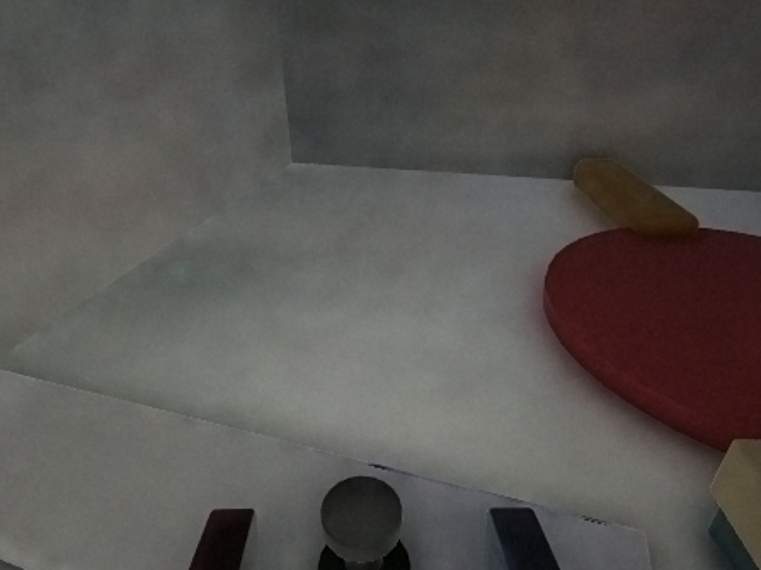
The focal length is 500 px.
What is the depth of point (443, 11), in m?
0.327
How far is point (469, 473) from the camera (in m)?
0.138
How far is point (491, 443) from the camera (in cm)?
14.8
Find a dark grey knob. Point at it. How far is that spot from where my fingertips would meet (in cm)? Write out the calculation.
Where the fingertips would meet: pixel (372, 546), depth ≈ 8.6 cm
Dark grey knob: pixel (371, 535), depth ≈ 9.0 cm
Forward = object depth − fingertip depth = 9.0 − 8.6 = 0.4 cm
Right of the fingertips ≈ 0.0 cm
Down from the fingertips ≈ 0.0 cm
Distance = √(forward² + right² + down²) = √(0.4² + 0.0² + 0.0²) = 0.4 cm
